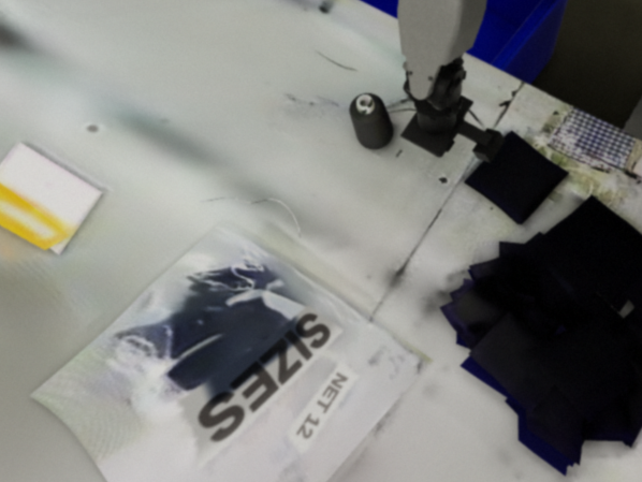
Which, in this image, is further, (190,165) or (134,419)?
(190,165)

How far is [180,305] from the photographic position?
1.417 m

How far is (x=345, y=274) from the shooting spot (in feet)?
4.682

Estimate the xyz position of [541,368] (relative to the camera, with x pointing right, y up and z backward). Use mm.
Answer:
(308, -178, -1270)

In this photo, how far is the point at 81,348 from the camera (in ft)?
4.794

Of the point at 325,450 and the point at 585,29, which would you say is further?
the point at 585,29

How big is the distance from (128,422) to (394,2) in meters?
1.485

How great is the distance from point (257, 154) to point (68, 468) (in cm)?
58.5

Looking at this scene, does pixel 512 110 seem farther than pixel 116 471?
Yes

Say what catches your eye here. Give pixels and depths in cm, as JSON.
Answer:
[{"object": "dark thread spool", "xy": [376, 131], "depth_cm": 142.9}]

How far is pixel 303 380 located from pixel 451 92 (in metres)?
0.478

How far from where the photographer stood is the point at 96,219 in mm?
1530

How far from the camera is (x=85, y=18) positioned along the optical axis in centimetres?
166.4

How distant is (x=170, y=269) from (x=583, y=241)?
64.6 cm

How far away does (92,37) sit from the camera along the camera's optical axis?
1649 millimetres

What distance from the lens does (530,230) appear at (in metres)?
1.400

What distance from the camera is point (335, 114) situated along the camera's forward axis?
1.518 m

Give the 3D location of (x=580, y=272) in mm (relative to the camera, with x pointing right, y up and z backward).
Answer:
(383, -46, -1345)
